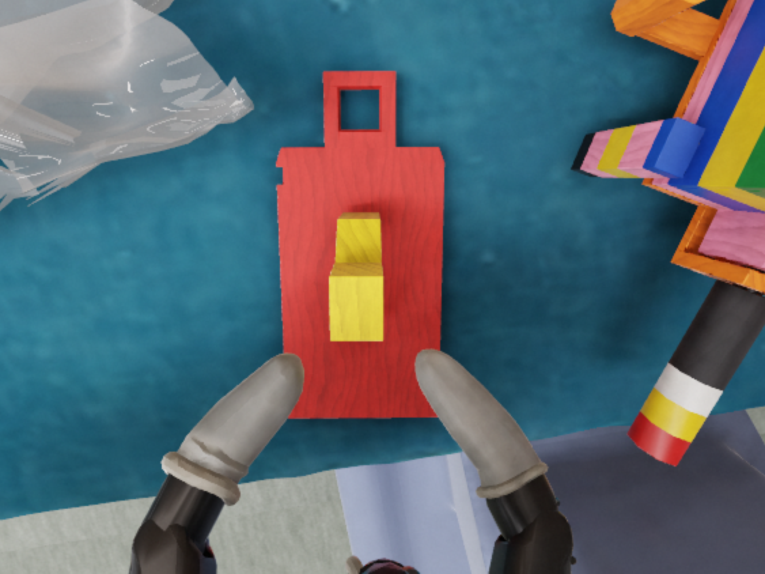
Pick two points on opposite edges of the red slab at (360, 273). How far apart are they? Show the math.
Physical span: about 15.4 cm
Endpoints: (359, 71), (362, 417)
Span in the image = sqrt((362 - 359)^2 + (417 - 71)^2) = 346 px
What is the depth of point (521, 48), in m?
0.179
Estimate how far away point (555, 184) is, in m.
0.188
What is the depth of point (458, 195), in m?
0.189
